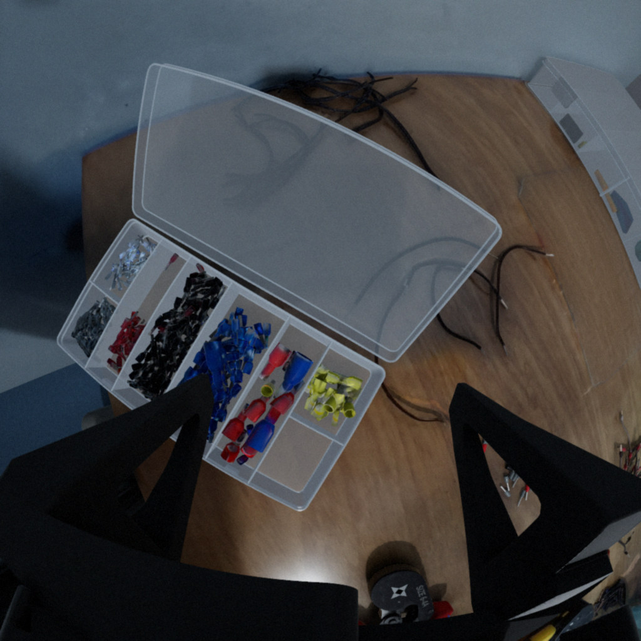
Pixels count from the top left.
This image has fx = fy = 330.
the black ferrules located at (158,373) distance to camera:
19.2 centimeters
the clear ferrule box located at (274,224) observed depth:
17.5 centimeters
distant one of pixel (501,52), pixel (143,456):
pixel (501,52)
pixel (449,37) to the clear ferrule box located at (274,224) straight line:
28.3 centimeters
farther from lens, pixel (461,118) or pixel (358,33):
pixel (461,118)
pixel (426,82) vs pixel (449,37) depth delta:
4.5 centimeters
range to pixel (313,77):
25.8 centimeters
